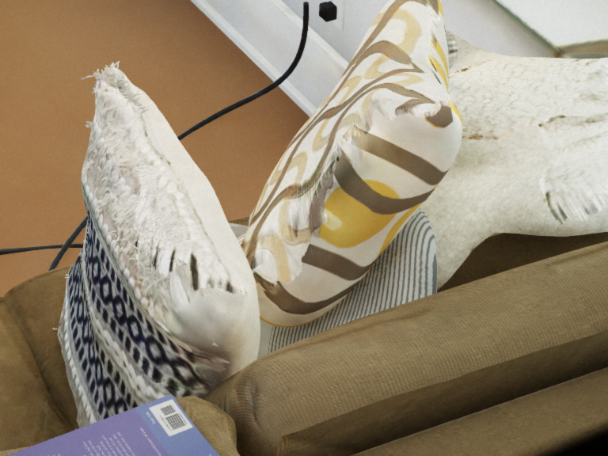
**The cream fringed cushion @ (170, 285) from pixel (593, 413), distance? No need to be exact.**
0.5 m

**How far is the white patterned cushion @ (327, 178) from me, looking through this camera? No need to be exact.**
2.8 m

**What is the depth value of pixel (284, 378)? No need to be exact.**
2.6 m

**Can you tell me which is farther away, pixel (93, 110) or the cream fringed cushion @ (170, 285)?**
pixel (93, 110)

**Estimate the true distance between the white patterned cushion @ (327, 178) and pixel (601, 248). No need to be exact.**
0.4 m

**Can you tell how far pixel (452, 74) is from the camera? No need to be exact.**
3.3 m

